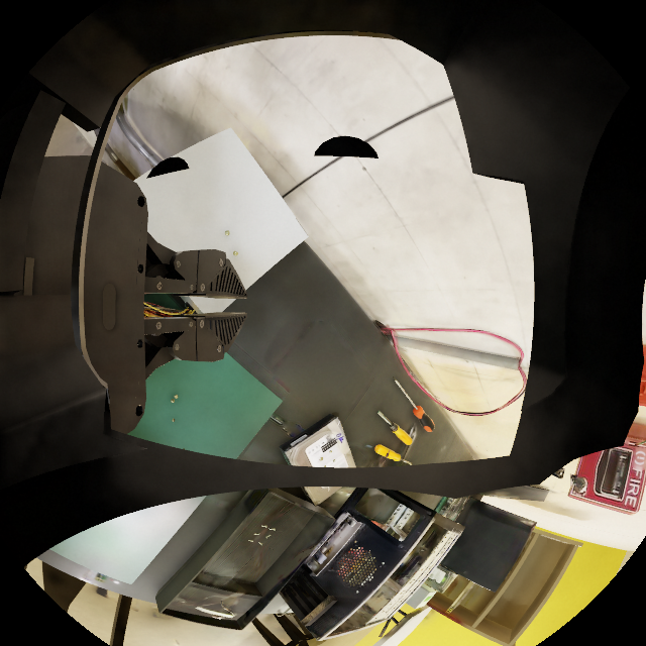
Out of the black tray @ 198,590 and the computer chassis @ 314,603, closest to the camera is the black tray.
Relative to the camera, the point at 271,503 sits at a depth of 34.1cm.
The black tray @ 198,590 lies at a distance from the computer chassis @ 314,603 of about 21.0cm.
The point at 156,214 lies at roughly 18.5cm from the camera.
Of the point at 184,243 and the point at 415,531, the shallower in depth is the point at 184,243.
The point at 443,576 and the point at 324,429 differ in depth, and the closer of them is the point at 324,429.
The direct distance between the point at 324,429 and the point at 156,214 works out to 34.4cm.
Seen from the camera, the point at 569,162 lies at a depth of 0.9cm.
